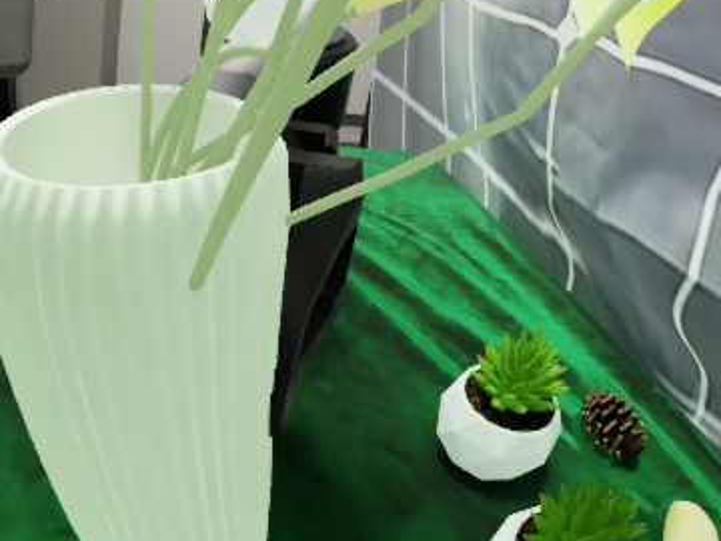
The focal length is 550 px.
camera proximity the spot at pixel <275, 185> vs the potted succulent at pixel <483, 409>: The spot at pixel <275, 185>.
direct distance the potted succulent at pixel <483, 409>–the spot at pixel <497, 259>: 10 inches.
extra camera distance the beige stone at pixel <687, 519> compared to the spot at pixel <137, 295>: 5 inches.
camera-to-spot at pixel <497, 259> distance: 19 inches.
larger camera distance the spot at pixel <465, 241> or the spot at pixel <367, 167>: The spot at pixel <367, 167>.
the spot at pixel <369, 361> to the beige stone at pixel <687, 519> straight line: 8 inches.
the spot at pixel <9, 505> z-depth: 8 inches.
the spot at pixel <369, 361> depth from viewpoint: 13 inches.
